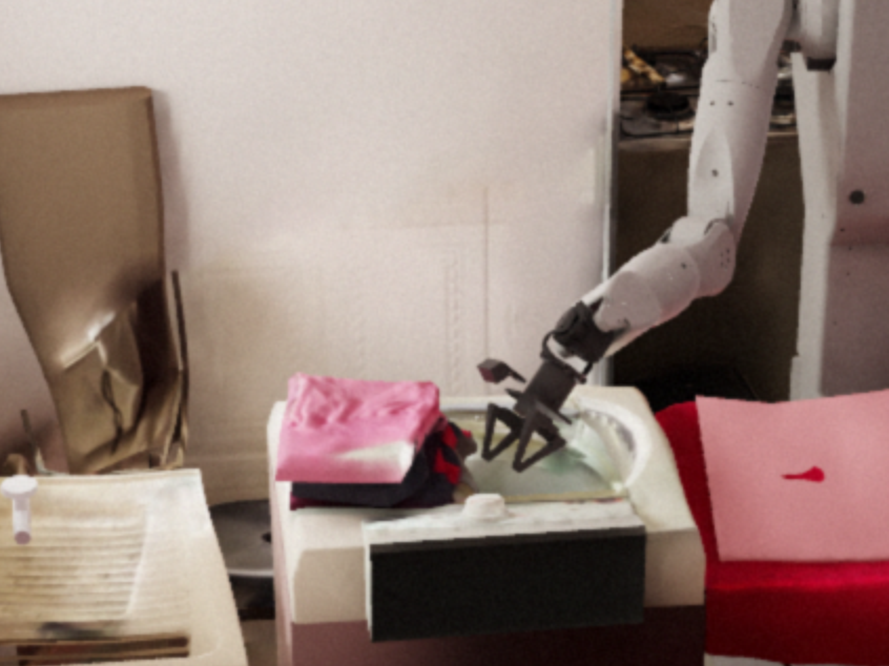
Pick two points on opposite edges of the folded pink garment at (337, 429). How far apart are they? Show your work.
Physical size ≈ 20.6 cm
Edge pixels: (282, 426), (428, 435)
Size in the image = √((428 − 282)² + (435 − 426)²) = 146 px
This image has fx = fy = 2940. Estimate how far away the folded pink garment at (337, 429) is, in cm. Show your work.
Depth = focal length × physical size / size in the image = 2940 × 20.6 / 146 = 414.8 cm
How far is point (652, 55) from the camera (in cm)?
585.8
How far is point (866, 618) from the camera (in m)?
4.224
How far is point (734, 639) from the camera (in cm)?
422.2
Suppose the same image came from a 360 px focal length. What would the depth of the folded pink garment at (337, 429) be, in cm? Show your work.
Depth = focal length × physical size / size in the image = 360 × 20.6 / 146 = 50.8 cm
